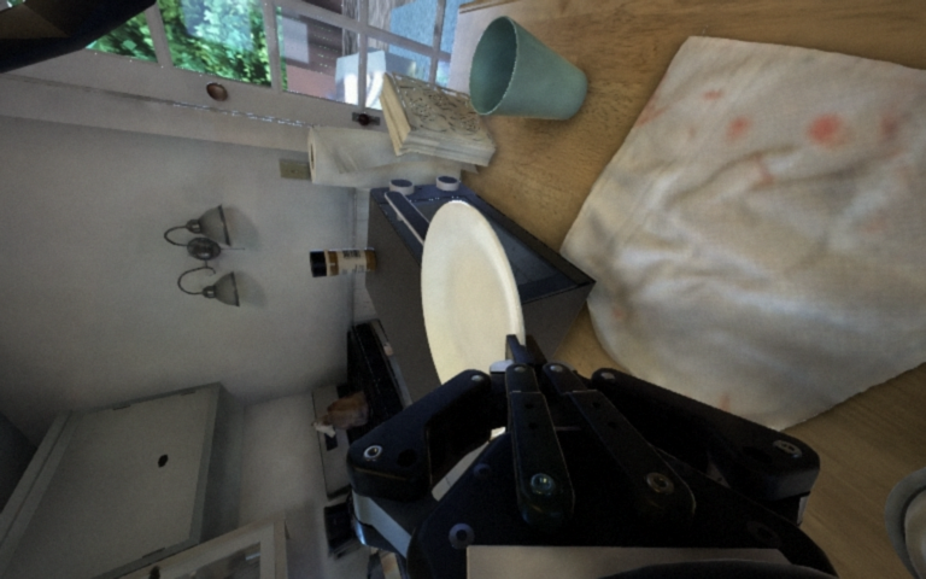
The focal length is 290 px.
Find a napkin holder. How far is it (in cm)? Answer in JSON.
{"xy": [422, 107], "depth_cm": 47.9}
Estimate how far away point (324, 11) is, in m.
1.186
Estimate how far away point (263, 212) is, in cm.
146.9
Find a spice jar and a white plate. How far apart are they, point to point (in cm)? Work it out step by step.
Spice jar: at (339, 261), depth ≈ 48.2 cm
White plate: at (461, 238), depth ≈ 22.5 cm
Offset across the image ≈ 20.3 cm
Depth offset = 48.2 - 22.5 = 25.7 cm
Total distance = √(offset across the image² + depth offset²) = √(20.3² + 25.7²) = 32.8 cm
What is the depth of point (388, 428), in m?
0.088
